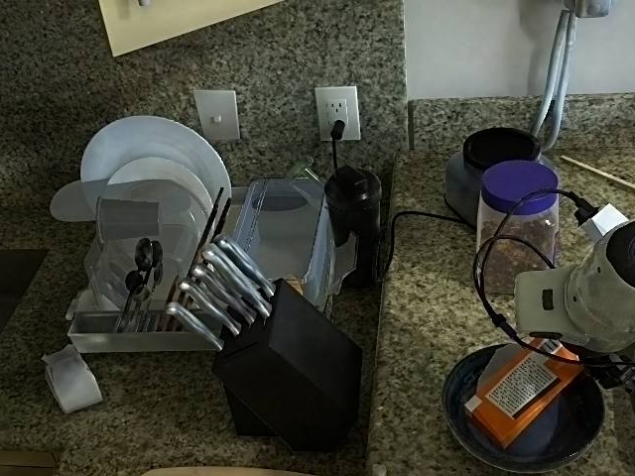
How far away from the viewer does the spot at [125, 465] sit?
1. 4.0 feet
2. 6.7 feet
1
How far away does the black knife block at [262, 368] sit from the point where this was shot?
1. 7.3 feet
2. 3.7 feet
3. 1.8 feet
2
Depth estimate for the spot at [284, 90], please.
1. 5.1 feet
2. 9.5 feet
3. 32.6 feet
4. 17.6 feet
1
